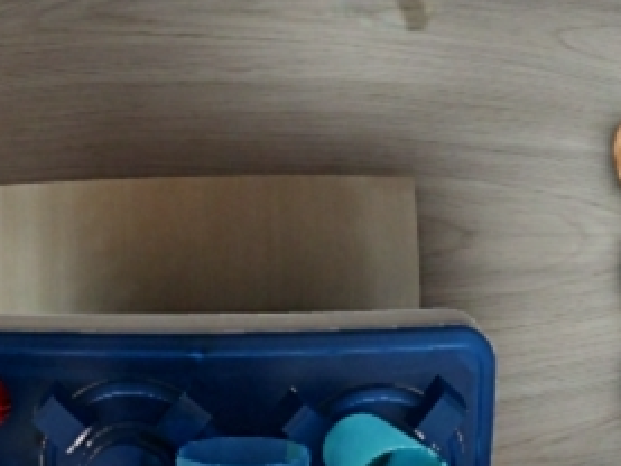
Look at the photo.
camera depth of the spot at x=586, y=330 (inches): 13.4
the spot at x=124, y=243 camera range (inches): 11.7
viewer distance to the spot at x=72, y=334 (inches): 7.1
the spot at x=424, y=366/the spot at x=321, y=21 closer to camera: spot at x=424, y=366
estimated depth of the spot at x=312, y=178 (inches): 12.6
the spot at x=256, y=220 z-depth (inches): 12.2
